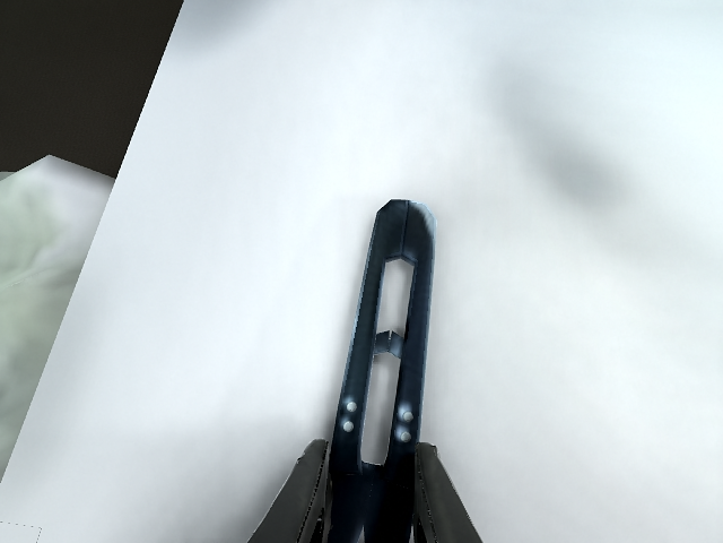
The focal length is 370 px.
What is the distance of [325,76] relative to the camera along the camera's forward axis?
0.490ft

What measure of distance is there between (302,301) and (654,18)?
7.40 inches

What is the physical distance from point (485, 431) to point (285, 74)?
15.0 cm

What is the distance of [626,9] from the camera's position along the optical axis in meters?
0.16

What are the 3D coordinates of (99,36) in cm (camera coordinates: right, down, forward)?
(-85.1, -76.3, 119.5)

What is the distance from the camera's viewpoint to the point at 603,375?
10.9 cm

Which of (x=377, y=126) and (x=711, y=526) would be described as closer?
(x=711, y=526)

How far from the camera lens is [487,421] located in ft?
0.35

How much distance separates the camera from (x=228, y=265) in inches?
4.86

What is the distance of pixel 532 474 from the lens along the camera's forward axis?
0.10m

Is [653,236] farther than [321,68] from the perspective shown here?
No

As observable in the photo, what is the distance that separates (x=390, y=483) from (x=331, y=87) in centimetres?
14.0

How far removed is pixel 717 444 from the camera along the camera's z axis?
0.336 feet

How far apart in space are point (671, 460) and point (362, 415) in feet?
0.28

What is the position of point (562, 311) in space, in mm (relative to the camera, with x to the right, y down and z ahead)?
(63, 13, 116)

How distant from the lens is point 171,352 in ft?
0.38

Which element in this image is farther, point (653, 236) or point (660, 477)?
point (653, 236)

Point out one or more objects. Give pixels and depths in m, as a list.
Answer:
- black thread snips (407, 238): 0.119 m
